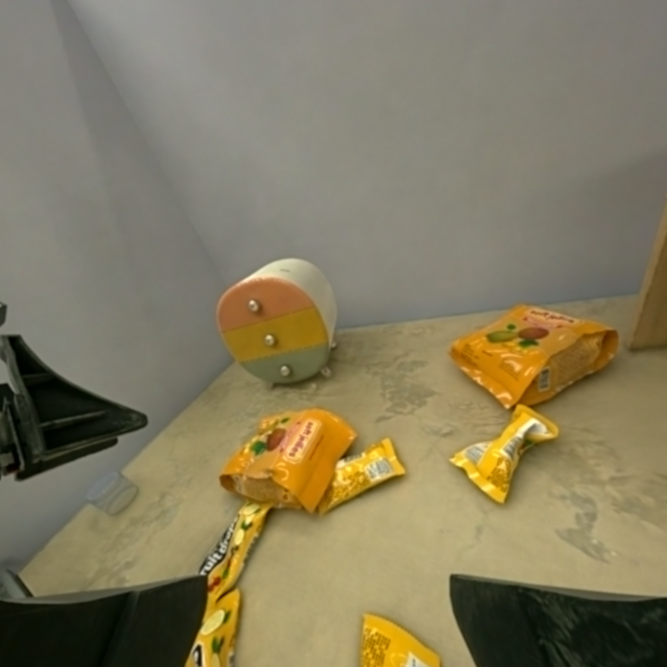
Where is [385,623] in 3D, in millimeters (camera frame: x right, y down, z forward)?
(45, 259, 202)

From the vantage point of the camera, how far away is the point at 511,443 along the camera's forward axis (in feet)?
0.910

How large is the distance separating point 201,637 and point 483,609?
1.010 feet

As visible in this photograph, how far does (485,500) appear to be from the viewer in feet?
0.883

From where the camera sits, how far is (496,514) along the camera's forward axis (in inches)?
10.06

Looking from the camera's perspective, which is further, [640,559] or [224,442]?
[224,442]

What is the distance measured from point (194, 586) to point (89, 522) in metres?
0.586

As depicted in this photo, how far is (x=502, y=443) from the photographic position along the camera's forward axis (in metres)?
0.281

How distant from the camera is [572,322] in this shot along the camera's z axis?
1.194 feet

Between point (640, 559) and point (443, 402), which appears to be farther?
point (443, 402)

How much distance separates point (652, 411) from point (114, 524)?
79.2cm

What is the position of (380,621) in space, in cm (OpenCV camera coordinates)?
(4.0, 25.9, 20.4)

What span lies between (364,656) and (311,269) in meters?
0.567

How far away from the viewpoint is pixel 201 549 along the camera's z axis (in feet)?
1.025

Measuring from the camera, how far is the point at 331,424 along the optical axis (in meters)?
0.375

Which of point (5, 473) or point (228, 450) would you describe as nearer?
point (5, 473)

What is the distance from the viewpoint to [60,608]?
3.8cm
